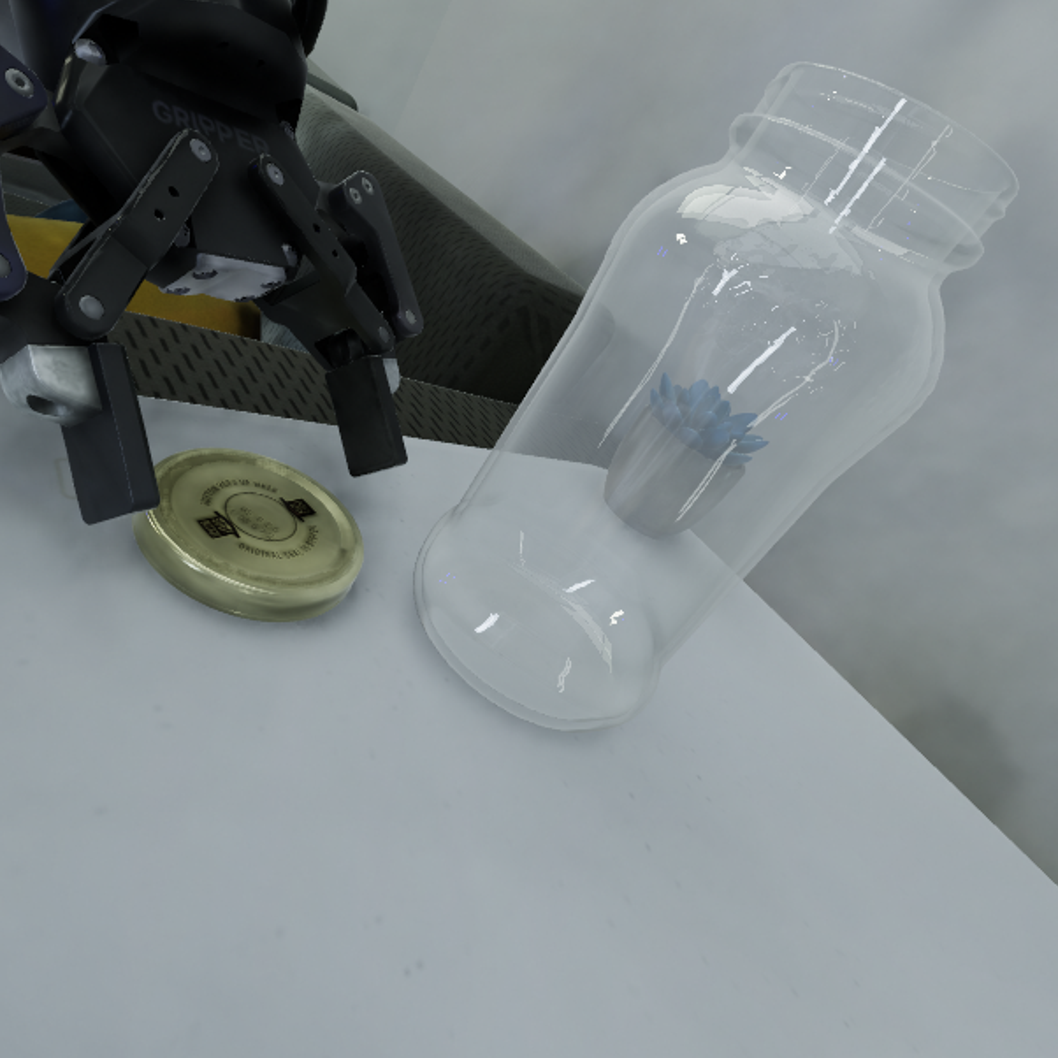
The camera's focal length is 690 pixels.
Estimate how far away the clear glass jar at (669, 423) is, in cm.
15.3
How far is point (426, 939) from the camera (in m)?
0.136
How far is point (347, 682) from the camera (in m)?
0.179
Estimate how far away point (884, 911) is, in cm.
21.1
